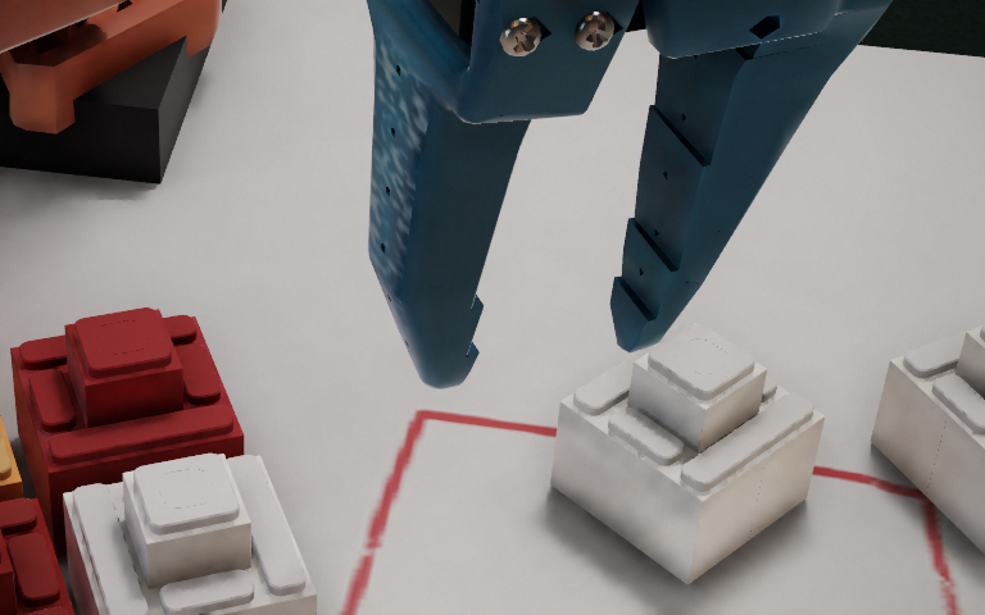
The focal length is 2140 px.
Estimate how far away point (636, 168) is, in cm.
44.9
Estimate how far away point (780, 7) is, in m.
0.270
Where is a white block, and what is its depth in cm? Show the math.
Position in the image: (712, 475)
Edges: (595, 379), (782, 516)
Span in the image = √((782 − 595)² + (516 − 379)²) = 232 px
Real span ≈ 4.0 cm
Depth = focal length × real span / span in the image = 2140 × 4.0 / 232 = 36.9 cm
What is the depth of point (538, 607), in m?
0.349
